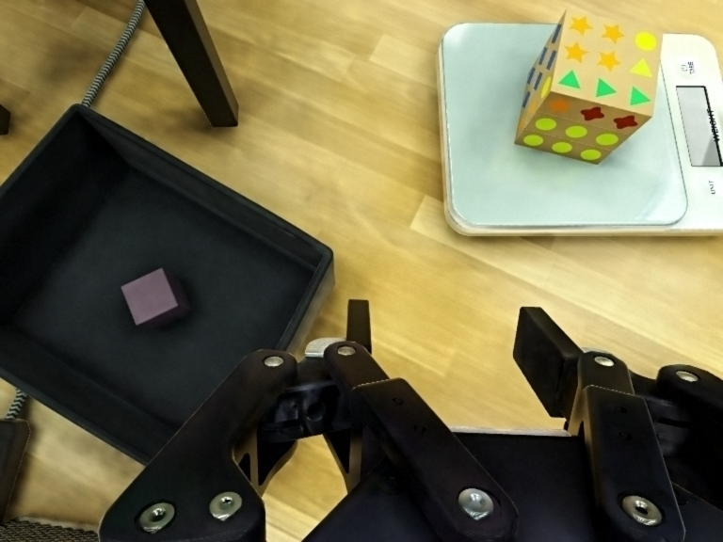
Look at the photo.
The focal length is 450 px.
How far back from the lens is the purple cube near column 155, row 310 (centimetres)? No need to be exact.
approximately 25 cm
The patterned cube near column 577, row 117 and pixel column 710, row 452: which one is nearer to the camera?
pixel column 710, row 452
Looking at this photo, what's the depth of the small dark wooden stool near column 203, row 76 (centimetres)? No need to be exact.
approximately 27 cm
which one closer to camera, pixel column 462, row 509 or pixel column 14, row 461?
pixel column 462, row 509
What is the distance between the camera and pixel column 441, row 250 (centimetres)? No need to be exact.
approximately 30 cm
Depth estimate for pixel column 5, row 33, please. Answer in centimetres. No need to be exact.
approximately 33 cm
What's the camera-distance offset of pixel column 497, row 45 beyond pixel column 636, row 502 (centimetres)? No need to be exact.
approximately 24 cm
